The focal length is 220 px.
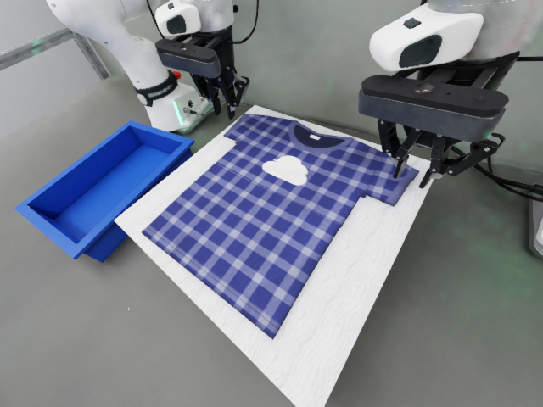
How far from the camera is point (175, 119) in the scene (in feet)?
2.25

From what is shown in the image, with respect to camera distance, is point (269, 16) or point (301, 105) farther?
point (301, 105)

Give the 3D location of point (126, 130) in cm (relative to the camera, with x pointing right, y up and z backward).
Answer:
(-45.5, 23.0, -63.9)

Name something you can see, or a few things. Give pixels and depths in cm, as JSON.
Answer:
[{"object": "board", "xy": [325, 316], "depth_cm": 30.3}]

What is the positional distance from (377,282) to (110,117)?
1067mm

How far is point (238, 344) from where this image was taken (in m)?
0.29

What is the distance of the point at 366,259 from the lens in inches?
13.58

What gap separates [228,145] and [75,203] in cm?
47.6

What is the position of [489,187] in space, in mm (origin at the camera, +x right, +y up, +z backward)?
(476, 35, -519)

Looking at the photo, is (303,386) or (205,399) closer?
(303,386)

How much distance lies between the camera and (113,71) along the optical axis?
1.08 metres

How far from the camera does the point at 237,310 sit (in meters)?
0.31

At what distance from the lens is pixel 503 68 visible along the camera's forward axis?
220 mm

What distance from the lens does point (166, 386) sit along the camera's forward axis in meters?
0.34

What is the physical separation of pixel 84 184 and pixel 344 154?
0.71 m

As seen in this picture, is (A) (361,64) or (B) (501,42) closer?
(B) (501,42)

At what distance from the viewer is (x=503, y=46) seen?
0.657 feet

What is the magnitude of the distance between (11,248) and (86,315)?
13.30 inches
